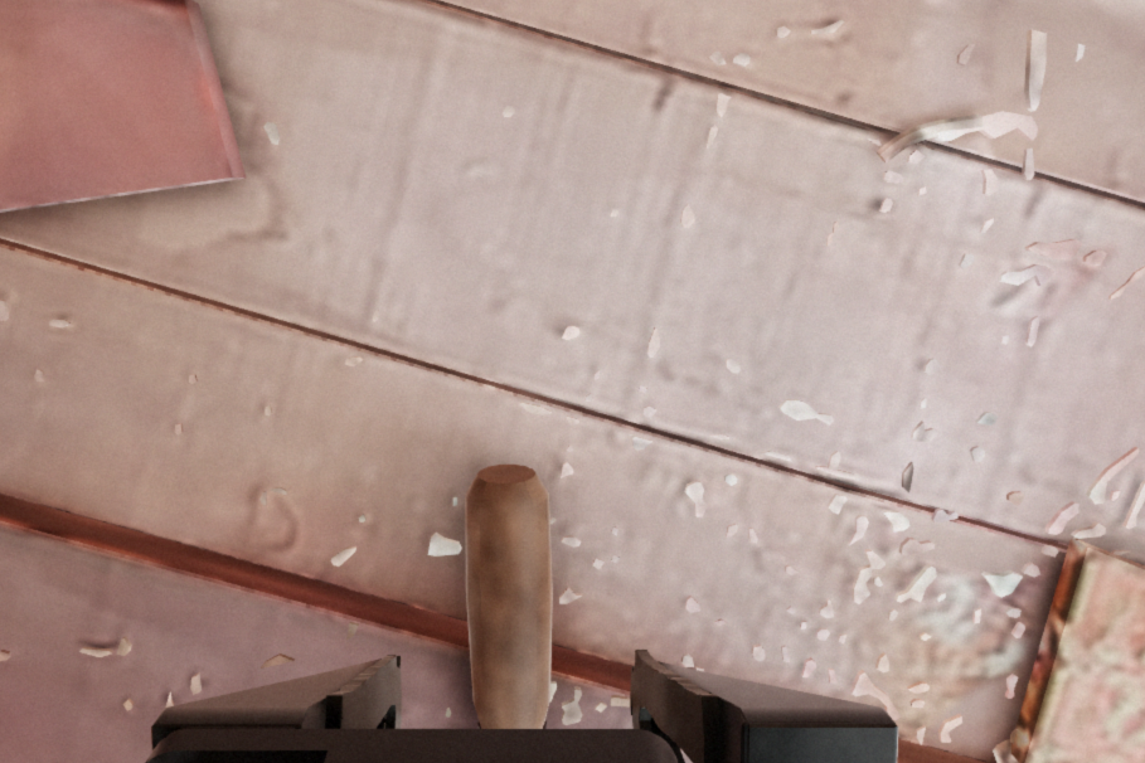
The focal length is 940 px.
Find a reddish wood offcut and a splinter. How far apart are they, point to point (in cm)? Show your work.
Reddish wood offcut: pixel (141, 96), depth ≈ 22.3 cm
Splinter: pixel (903, 141), depth ≈ 23.0 cm
Offset across the image ≈ 18.4 cm
Depth offset = 23.0 - 22.3 = 0.7 cm
Straight-line distance = √(offset across the image² + depth offset²) = √(18.4² + 0.7²) = 18.4 cm
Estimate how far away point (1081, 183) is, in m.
0.23
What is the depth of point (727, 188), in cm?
23.4
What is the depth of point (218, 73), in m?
0.23
